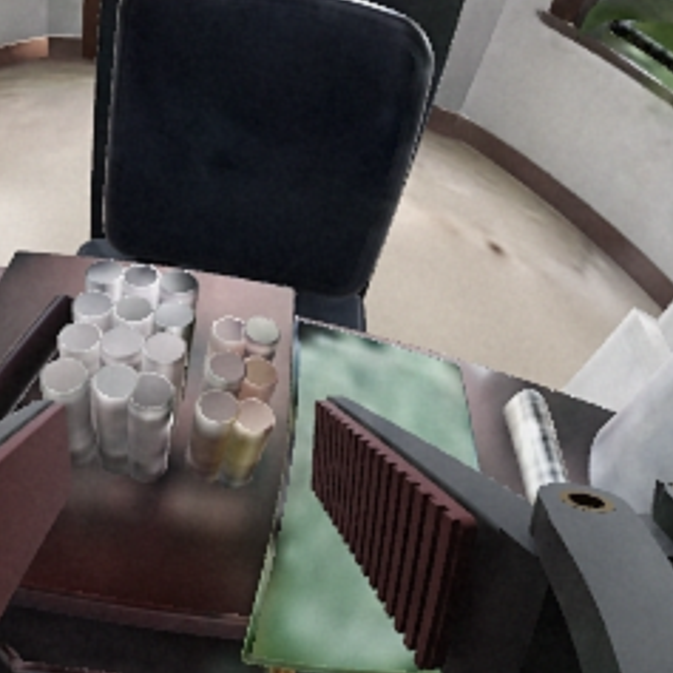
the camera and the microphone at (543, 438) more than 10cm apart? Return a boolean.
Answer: true
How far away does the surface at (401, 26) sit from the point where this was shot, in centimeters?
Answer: 51.3cm
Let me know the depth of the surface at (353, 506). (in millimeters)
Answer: 88mm
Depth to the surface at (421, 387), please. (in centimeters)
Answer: 25.3cm
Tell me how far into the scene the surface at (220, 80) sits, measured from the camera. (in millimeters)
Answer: 534mm
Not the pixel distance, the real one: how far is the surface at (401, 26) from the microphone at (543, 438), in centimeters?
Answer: 45.6cm
